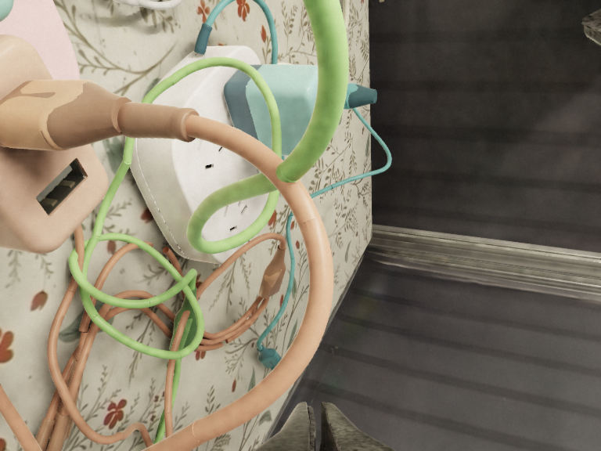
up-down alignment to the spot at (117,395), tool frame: Down 0.033 m
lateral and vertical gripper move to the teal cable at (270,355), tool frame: Left 0.028 m, then down 0.079 m
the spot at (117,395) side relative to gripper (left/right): Left
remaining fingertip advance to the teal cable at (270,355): 0.204 m
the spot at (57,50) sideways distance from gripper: Left 0.080 m
